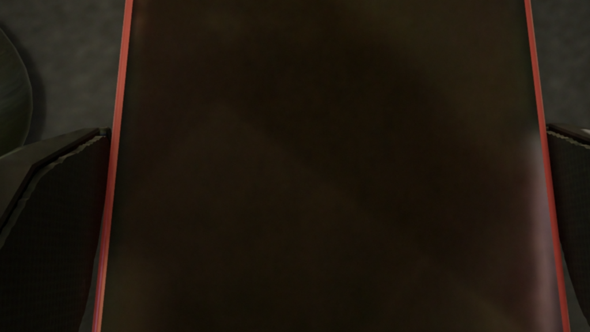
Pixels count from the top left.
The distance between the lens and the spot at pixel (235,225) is 3.8 inches.
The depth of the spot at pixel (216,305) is 3.7 inches.
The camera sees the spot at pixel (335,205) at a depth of 3.9 inches.
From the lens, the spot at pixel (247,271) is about 3.7 inches away.
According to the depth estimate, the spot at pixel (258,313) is 3.7 inches from the camera.
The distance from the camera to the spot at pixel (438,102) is 4.1 inches.
